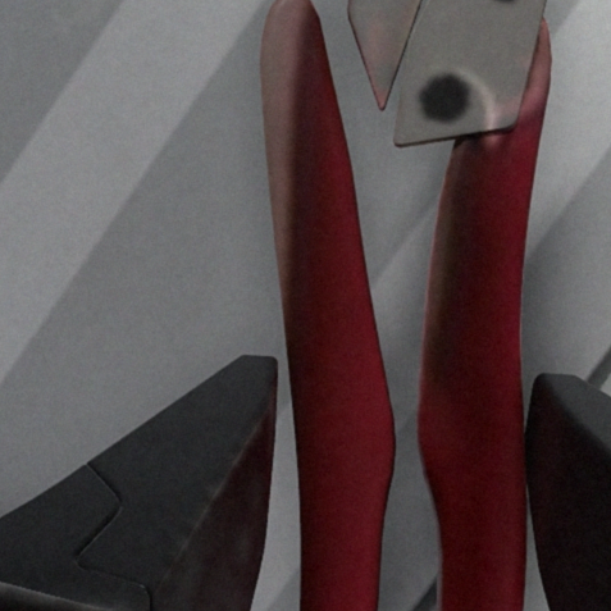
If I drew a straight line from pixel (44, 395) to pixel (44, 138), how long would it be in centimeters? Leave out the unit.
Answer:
3.9
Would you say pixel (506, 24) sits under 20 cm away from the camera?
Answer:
yes
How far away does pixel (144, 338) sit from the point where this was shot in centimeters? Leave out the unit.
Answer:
14.8
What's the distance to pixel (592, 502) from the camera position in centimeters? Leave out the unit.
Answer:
8.6
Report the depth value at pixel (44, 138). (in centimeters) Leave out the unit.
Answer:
14.7
